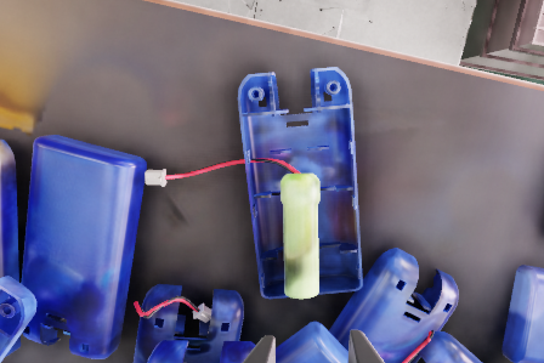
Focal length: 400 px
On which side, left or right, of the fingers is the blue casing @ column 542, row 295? right
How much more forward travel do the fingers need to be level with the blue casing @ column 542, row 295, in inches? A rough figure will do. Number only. 2
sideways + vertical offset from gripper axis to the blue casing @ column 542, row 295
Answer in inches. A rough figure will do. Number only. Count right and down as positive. 4, 1
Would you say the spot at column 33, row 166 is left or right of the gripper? left
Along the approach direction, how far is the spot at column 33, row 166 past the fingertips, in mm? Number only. 56
